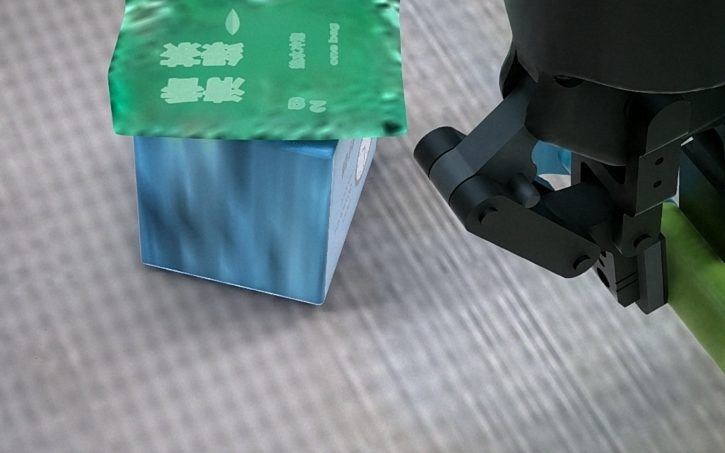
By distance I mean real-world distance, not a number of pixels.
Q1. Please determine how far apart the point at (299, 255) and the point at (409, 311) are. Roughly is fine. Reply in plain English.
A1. Straight-line distance, the point at (299, 255) to the point at (409, 311): 5cm.

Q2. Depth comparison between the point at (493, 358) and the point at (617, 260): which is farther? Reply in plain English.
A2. Comparing the point at (617, 260) and the point at (493, 358), the more distant object is the point at (493, 358).

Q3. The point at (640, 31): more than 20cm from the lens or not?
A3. Yes.

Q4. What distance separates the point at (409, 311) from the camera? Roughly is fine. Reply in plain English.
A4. The depth of the point at (409, 311) is 65cm.

